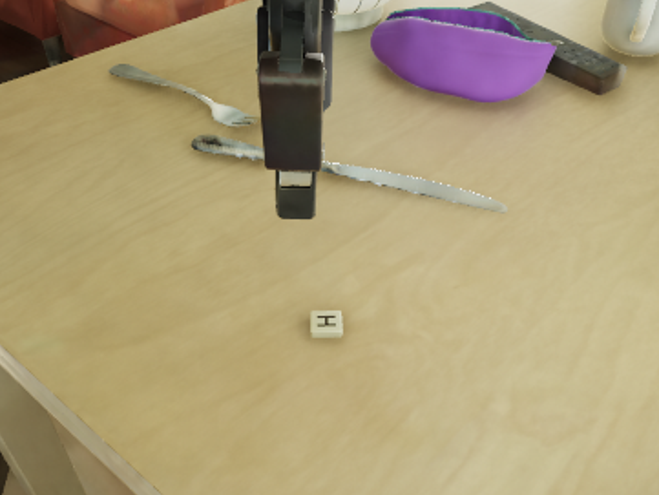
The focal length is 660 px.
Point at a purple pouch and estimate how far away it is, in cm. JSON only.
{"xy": [512, 66], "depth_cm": 59.6}
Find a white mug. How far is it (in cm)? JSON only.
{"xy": [639, 24], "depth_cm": 63.0}
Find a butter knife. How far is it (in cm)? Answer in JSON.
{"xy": [367, 176], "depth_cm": 50.7}
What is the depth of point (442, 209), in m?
0.487
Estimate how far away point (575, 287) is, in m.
0.431
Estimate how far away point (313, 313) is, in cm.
39.6
